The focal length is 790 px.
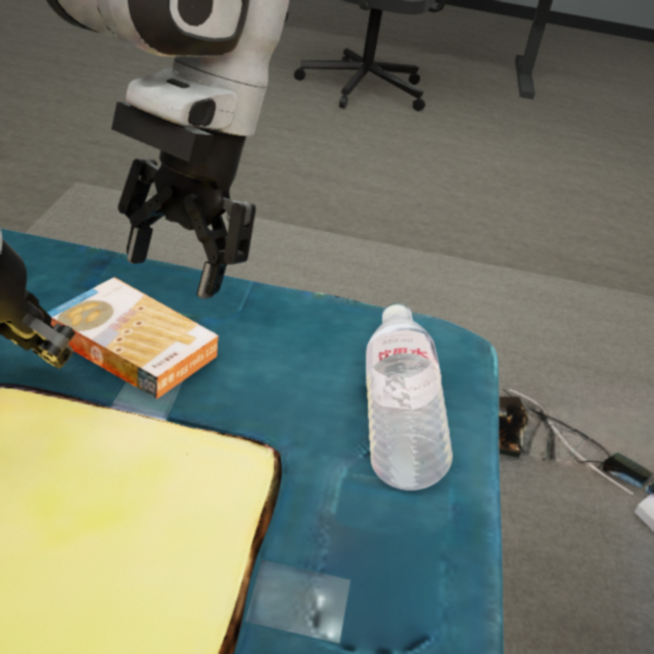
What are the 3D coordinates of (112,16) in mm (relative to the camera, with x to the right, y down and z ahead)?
(-170, -247, 632)

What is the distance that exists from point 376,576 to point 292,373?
25.2cm

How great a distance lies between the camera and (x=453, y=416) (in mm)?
793

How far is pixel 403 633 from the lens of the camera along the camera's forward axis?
1.925 feet

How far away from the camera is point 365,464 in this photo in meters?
0.722

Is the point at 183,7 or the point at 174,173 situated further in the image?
the point at 174,173

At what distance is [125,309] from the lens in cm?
81.6

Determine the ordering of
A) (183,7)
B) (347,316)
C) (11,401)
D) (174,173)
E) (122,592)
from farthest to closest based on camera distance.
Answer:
1. (347,316)
2. (174,173)
3. (11,401)
4. (183,7)
5. (122,592)

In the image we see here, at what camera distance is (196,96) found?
26.63 inches

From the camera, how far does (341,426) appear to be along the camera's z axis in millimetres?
759

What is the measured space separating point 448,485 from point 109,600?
306 millimetres

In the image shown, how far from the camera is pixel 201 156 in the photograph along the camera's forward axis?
27.17 inches

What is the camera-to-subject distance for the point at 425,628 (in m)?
0.592

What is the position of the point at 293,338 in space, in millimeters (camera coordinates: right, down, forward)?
(-36, 13, 862)

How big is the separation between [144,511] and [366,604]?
0.629 ft

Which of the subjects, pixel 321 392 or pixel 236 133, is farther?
pixel 321 392

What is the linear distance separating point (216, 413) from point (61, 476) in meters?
0.153
